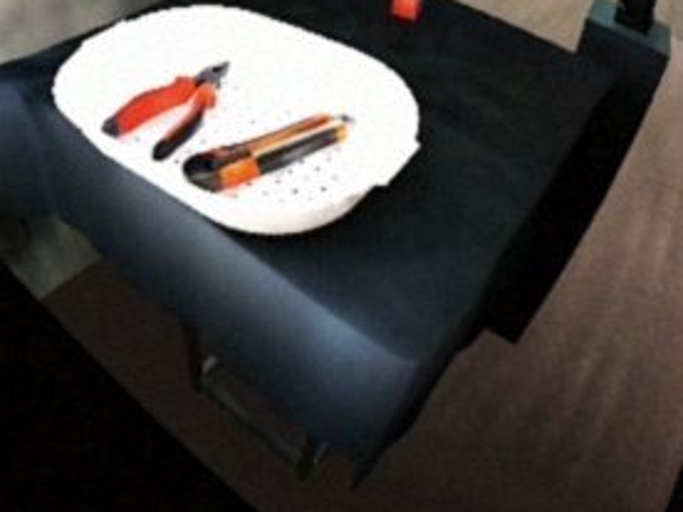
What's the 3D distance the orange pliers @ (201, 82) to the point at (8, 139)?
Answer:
About 246 millimeters.
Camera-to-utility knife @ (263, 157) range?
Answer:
About 422 millimeters.
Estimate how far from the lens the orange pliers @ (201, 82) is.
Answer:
About 488 millimeters.
